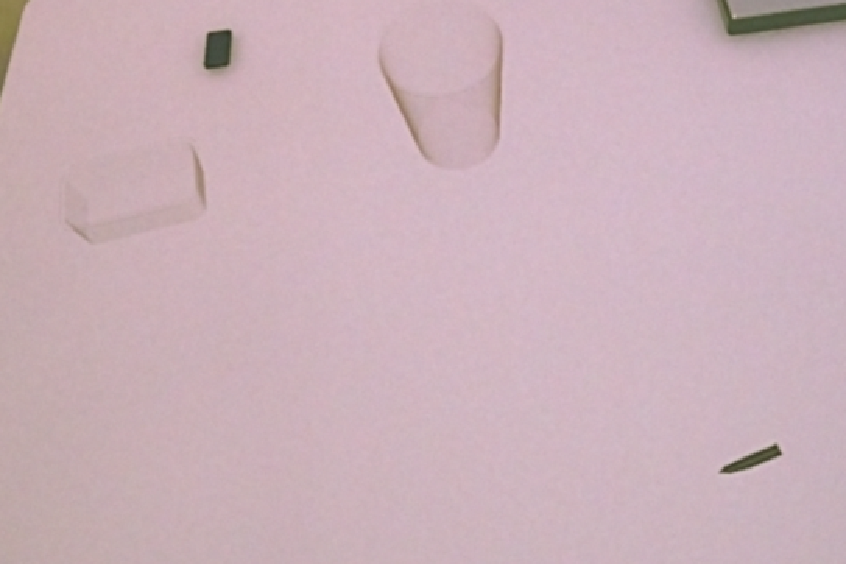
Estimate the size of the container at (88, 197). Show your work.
Actual size ≈ 9.6 cm
Edges: (59, 210), (203, 174)
Size in pixels = √((203 - 59)² + (210 - 174)²) = 148 px
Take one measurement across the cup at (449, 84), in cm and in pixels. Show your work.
Actual size ≈ 7.0 cm
Edges: (387, 84), (501, 84)
Size in pixels = 501 - 387 = 114 px
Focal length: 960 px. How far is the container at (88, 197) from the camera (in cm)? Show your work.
Distance from the camera = focal length × actual size / size in pixels = 960 × 9.6 / 148 = 62.3 cm
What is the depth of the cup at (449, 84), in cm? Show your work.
Distance from the camera = focal length × actual size / size in pixels = 960 × 7.0 / 114 = 58.9 cm
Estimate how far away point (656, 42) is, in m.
0.671
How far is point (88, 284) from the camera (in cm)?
61.9
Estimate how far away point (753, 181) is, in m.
0.597
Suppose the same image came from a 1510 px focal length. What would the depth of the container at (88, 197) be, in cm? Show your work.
Distance from the camera = focal length × actual size / size in pixels = 1510 × 9.6 / 148 = 97.9 cm
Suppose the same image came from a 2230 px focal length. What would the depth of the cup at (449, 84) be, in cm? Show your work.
Distance from the camera = focal length × actual size / size in pixels = 2230 × 7.0 / 114 = 136.9 cm
